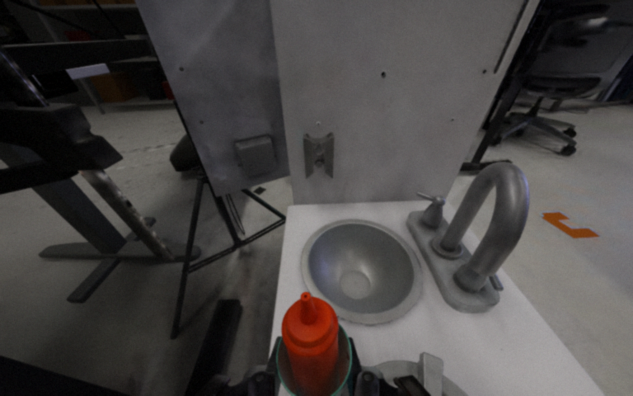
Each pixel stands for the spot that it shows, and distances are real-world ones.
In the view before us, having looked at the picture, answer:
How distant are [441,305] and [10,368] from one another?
423mm

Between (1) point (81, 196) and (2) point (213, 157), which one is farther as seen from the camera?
(1) point (81, 196)

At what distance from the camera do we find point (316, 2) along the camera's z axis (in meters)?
0.221

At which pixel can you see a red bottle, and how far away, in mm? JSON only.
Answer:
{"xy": [318, 359], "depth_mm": 119}

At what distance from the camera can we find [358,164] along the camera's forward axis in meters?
0.345

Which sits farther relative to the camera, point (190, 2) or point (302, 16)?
point (190, 2)

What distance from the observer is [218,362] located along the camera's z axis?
0.545m

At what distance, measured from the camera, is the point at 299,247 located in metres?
0.318

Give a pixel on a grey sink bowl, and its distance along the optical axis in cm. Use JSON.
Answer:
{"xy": [340, 270], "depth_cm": 35.1}

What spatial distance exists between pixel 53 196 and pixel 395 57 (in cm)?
99.1

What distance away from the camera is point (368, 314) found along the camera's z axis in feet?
0.777

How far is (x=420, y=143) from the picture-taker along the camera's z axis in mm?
325

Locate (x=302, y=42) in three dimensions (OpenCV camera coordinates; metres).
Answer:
(-0.016, -0.179, 0.242)

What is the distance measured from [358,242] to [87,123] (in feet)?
1.131

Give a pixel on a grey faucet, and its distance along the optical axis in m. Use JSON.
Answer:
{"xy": [499, 247], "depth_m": 0.161}

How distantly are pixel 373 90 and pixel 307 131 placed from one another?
0.105m

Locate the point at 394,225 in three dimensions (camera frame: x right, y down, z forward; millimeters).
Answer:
(130, 46, 349)

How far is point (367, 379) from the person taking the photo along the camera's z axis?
114 mm

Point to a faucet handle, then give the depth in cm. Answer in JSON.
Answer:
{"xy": [438, 201], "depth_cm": 29.7}

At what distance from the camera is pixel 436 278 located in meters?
0.267

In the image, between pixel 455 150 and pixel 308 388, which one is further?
pixel 455 150
